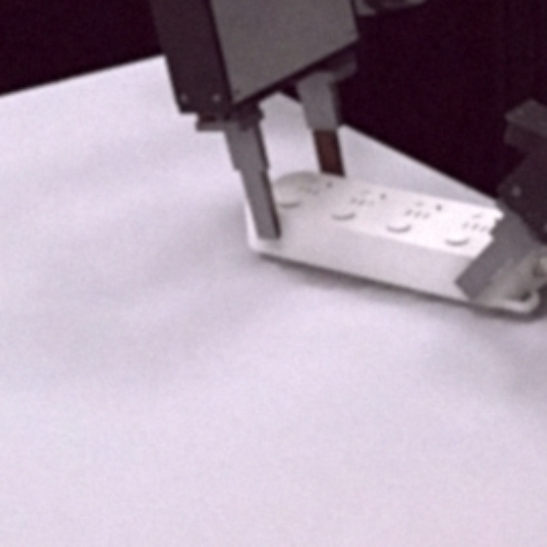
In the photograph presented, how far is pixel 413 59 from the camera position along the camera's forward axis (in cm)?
278.3

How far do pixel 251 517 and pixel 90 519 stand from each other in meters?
0.083

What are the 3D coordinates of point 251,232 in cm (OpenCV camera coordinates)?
(-1.4, -2.6, 125.4)

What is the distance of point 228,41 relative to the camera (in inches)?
45.89

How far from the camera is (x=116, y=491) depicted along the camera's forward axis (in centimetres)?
100.4

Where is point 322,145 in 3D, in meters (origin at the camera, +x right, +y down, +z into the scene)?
(0.032, -0.084, 1.275)

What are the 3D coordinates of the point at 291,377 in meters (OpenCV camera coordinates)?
(0.011, 0.060, 1.107)

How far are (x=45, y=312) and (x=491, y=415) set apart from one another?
31.2 cm

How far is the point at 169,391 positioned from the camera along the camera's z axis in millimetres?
1102

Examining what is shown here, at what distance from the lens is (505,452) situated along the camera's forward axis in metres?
1.009

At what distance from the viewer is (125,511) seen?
0.985 metres

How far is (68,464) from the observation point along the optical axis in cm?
103.3

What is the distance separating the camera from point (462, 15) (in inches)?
107.88

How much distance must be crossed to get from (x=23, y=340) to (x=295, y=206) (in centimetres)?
19.7

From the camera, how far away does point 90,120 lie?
150.9 centimetres
